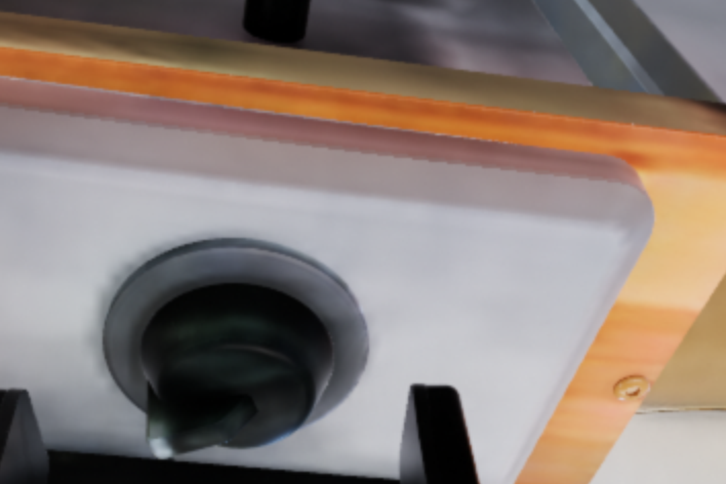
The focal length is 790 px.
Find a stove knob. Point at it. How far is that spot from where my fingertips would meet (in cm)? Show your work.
Where the fingertips would meet: pixel (223, 397), depth ≈ 13.5 cm
Stove knob: pixel (197, 361), depth ≈ 13.3 cm
Ahead = object depth - fingertip depth = 13.3 - 13.5 = -0.2 cm
Right of the fingertips ≈ -0.4 cm
Down from the fingertips ≈ -0.6 cm
Distance = √(ahead² + right² + down²) = √((-0.2)² + (-0.4)² + (-0.6)²) = 0.7 cm
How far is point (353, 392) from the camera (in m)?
0.159
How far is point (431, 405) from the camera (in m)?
0.119
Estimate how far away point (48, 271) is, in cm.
13.8
